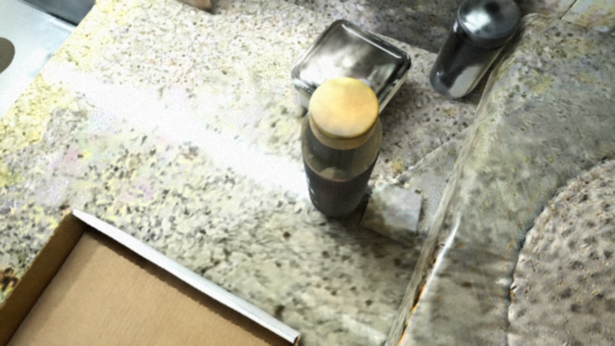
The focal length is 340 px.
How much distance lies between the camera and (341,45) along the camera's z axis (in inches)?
17.50

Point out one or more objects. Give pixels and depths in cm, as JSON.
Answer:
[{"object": "small black canister", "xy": [461, 74], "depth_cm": 43.6}, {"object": "small grey block", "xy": [387, 206], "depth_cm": 43.5}]

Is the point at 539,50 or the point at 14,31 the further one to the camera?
the point at 14,31

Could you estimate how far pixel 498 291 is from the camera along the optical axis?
0.985 feet

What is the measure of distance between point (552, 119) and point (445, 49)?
0.151 meters

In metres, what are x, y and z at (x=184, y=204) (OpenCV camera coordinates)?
(-0.167, 0.043, 0.464)

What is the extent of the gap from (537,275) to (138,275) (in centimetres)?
44.0

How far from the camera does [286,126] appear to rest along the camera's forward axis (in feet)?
1.614

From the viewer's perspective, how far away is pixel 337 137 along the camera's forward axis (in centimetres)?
23.5

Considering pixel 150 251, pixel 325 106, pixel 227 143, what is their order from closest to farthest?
pixel 325 106
pixel 150 251
pixel 227 143

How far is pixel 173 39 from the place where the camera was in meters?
0.553

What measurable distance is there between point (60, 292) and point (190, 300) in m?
0.169

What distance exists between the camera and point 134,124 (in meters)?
0.507

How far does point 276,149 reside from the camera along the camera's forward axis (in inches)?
18.97

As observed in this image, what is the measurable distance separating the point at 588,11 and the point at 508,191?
220 millimetres

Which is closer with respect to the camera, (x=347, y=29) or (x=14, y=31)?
(x=347, y=29)

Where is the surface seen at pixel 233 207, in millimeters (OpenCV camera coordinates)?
(-99, 46, 459)

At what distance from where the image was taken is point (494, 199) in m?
0.326
